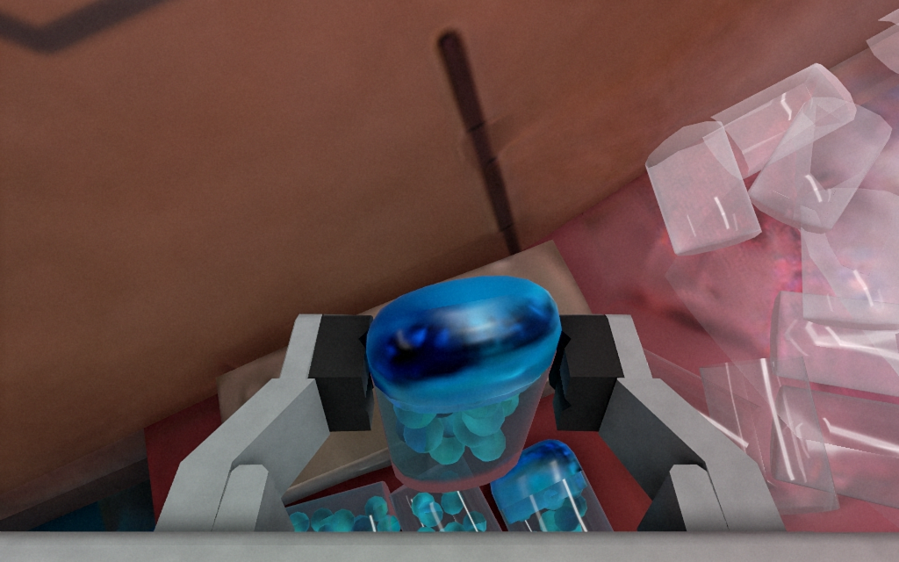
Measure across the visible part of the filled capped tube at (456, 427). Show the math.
Actual size ≈ 3.3 cm
Edges: (385, 438), (533, 416)
Apparent size = sqrt((533 - 385)^2 + (438 - 416)^2) = 150 px
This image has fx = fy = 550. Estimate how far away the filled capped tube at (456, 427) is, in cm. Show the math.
Depth = focal length * actual size / apparent size = 550 * 3.3 / 150 = 12.1 cm
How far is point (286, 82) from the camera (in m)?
0.14
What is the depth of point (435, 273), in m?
0.25
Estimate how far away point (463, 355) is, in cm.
9.2
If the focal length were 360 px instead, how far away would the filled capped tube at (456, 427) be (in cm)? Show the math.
Depth = focal length * actual size / apparent size = 360 * 3.3 / 150 = 7.9 cm
